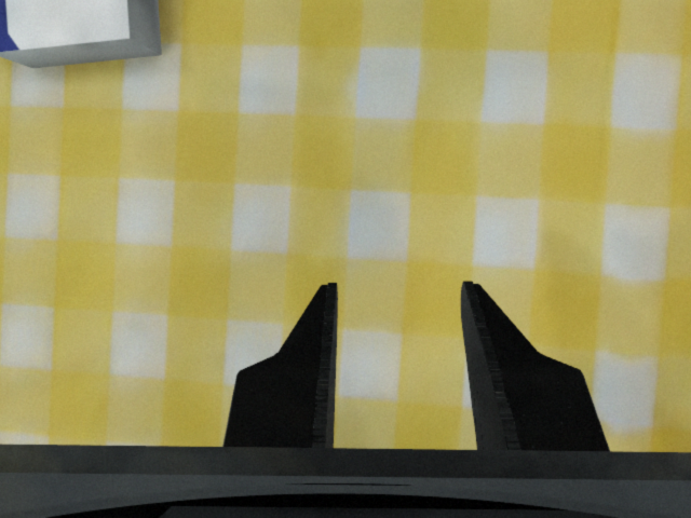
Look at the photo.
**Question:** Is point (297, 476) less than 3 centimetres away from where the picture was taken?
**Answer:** Yes

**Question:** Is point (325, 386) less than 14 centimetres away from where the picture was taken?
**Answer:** Yes

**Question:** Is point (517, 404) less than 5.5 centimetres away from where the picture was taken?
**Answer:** No

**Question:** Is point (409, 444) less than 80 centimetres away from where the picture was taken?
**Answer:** Yes

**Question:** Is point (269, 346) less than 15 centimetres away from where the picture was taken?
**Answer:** No

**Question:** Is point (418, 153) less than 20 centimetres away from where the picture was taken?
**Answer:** No

